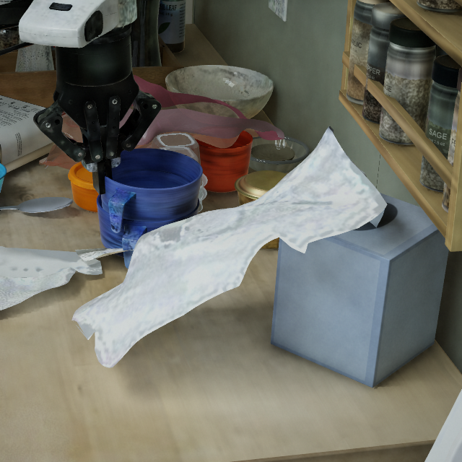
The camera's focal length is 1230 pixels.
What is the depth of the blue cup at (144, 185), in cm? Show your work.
True size ≈ 11.0 cm
Endpoints: (101, 196), (202, 171)
Apparent size = √((202 - 101)² + (196 - 171)²) = 104 px
Depth = focal length × true size / apparent size = 1230 × 11.0 / 104 = 130.1 cm
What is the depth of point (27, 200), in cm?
140.4
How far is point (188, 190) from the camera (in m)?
1.254
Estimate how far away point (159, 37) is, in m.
1.824
